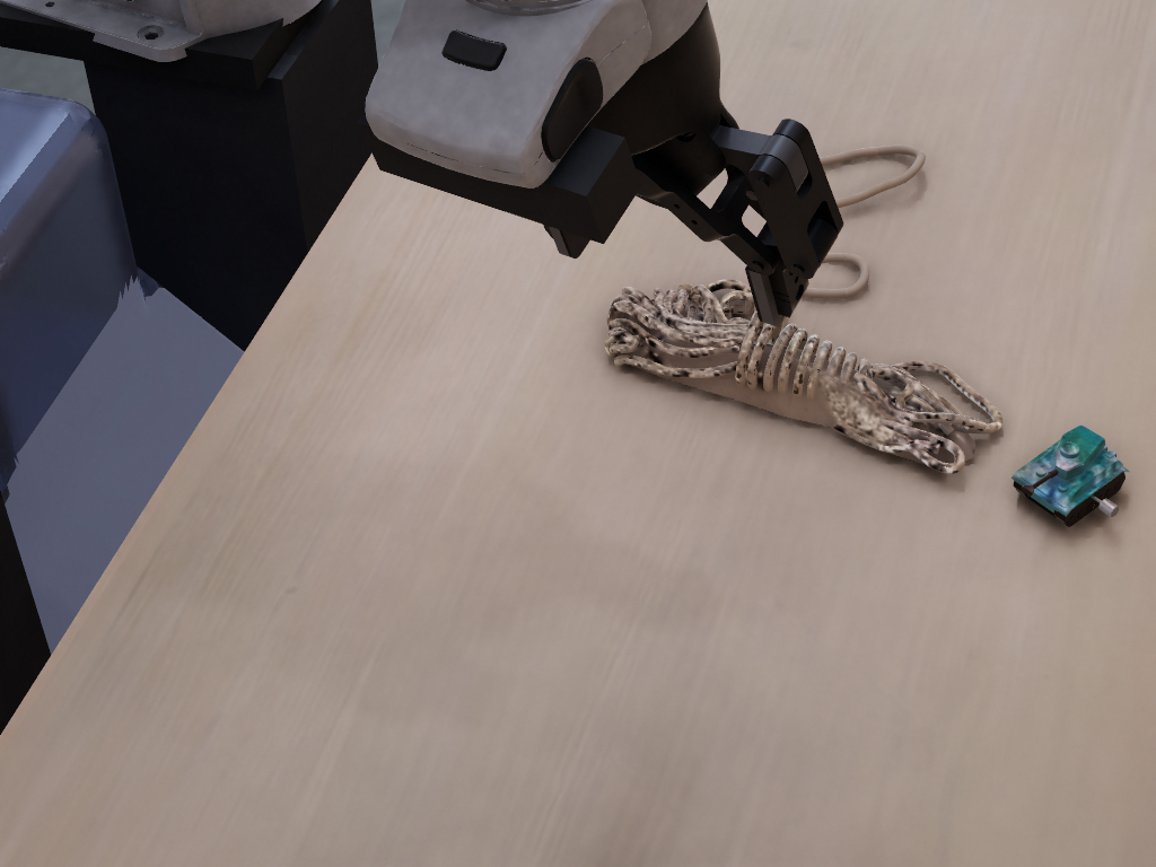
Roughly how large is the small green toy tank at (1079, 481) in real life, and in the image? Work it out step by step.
Actual size ≈ 4.5 cm
Opposite edges: (1044, 509), (1116, 453)
Apparent size = √((1116 − 1044)² + (509 − 453)²) = 91 px
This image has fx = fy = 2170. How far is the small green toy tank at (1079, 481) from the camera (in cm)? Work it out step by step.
Depth = focal length × actual size ÷ apparent size = 2170 × 4.5 ÷ 91 = 107.3 cm
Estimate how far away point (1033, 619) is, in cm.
101.0
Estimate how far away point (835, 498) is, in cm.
106.9
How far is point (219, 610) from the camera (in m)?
1.029
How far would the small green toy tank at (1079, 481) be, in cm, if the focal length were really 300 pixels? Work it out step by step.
Depth = focal length × actual size ÷ apparent size = 300 × 4.5 ÷ 91 = 14.8 cm
